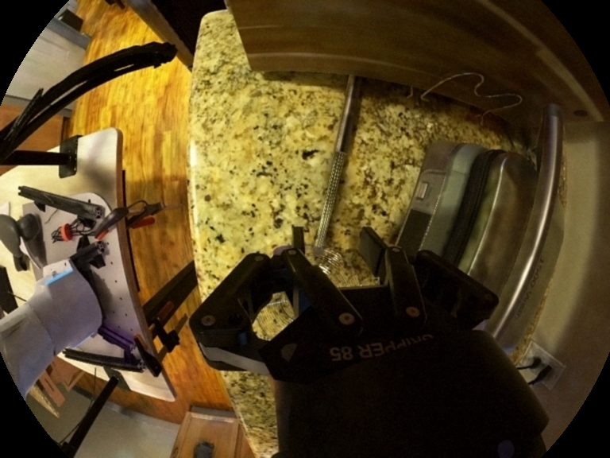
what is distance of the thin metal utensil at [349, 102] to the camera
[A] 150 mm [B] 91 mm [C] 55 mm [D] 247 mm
[D]
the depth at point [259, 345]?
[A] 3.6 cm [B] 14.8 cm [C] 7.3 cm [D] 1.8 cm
[C]
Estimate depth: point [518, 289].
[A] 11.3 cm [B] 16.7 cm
[A]
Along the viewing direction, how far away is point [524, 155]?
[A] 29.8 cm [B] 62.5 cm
[A]
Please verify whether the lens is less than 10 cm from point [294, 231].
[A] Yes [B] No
[B]
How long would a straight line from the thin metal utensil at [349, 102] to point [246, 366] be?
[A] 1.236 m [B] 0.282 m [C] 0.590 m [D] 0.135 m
[B]
